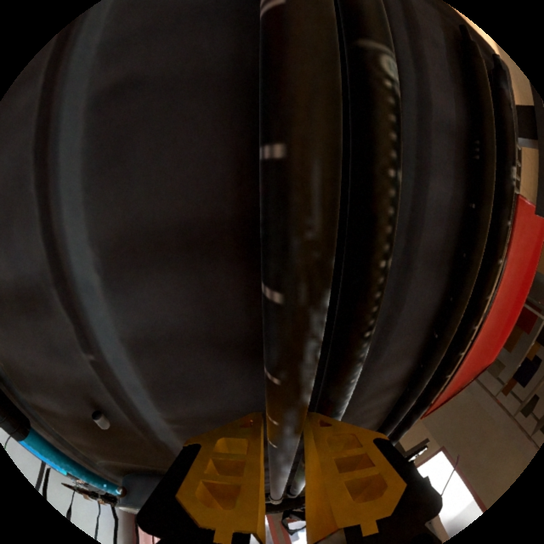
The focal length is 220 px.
(1) The spot at column 125, row 246 and the spot at column 372, row 364: which is further from the camera?
Solution: The spot at column 372, row 364
(2) Tell me the distance from the camera to the spot at column 364, row 331.
Solution: 67 mm
(3) What depth would a depth sensor at the camera report for the spot at column 184, row 441?
Solution: 103 mm
(4) What's the camera's distance to the spot at column 130, row 407?
Solution: 83 mm
(5) distance the spot at column 465, row 263 and the spot at column 180, row 403
Solution: 157 mm
(6) What is the distance between the camera and the spot at column 465, row 263?
Solution: 82 mm
(7) For the log: distance between the spot at column 184, row 441 and the spot at column 130, row 407?
Solution: 46 mm
(8) What's the z-distance of the spot at column 180, row 403 from the camera?
Solution: 86 mm
